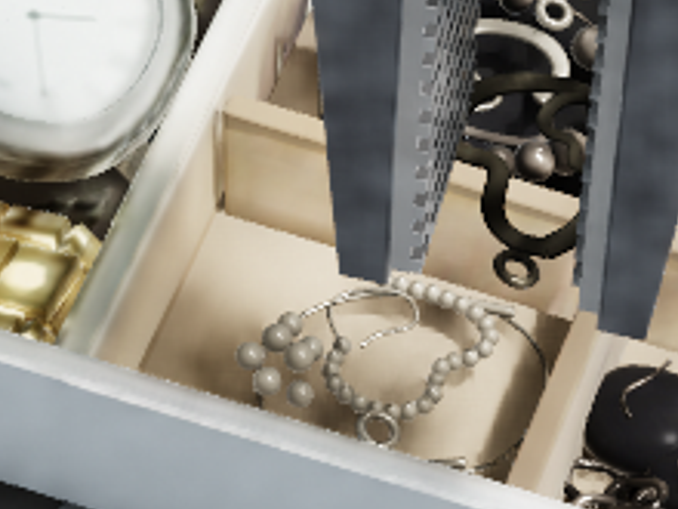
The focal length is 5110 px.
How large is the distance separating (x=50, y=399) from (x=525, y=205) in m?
0.057

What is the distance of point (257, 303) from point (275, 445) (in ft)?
0.137

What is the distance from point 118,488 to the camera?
55.0cm

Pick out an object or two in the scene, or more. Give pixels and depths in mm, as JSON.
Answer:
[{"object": "round silver watch", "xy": [78, 41], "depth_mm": 577}, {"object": "open heart jewelry", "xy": [543, 248], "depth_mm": 484}]

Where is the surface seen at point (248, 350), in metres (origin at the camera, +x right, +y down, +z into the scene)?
(-0.010, 0.010, 0.557)

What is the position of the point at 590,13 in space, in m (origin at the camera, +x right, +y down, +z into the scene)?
(0.029, -0.028, 0.587)

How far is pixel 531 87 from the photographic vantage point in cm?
49.4

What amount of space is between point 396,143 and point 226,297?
4.26 inches

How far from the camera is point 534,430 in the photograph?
0.539 m

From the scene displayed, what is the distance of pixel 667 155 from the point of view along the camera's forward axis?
457 mm

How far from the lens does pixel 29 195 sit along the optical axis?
0.581m

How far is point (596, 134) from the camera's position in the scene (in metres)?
0.458

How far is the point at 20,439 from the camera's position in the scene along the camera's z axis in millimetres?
550

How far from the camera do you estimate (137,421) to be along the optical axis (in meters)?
0.538
